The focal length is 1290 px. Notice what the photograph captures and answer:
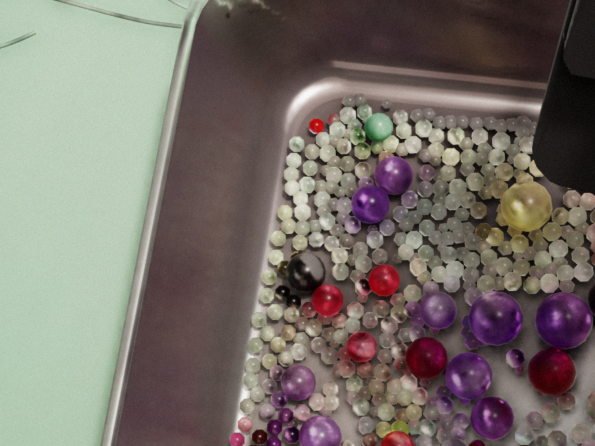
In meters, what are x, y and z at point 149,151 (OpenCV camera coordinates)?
(-0.038, -0.019, 0.333)

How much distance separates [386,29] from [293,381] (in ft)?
0.292

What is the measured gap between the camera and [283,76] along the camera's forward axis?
0.330 meters

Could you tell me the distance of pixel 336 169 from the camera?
1.055 ft

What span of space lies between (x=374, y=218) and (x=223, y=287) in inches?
1.59

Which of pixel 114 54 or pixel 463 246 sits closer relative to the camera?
pixel 463 246

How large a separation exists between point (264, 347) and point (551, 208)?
77 mm

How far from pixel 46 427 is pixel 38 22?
0.359 ft

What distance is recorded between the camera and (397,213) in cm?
31.7

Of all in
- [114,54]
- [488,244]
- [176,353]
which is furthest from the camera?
[114,54]

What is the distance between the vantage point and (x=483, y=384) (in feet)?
0.975

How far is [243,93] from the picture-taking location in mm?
316

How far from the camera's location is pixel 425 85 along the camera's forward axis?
1.089 feet

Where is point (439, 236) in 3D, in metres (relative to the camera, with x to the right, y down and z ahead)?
(0.035, 0.003, 0.315)

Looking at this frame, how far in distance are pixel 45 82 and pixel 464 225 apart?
0.117m

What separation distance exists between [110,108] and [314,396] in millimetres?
95

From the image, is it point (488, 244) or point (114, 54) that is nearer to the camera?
point (488, 244)

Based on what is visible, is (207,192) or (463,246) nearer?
(207,192)

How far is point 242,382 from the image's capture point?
1.020ft

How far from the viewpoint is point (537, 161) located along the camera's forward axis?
17.5 cm

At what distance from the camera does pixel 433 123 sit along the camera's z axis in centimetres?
32.5

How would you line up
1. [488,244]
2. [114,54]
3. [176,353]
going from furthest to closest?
[114,54] → [488,244] → [176,353]

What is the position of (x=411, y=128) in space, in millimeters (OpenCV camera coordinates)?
(29, -24, 324)
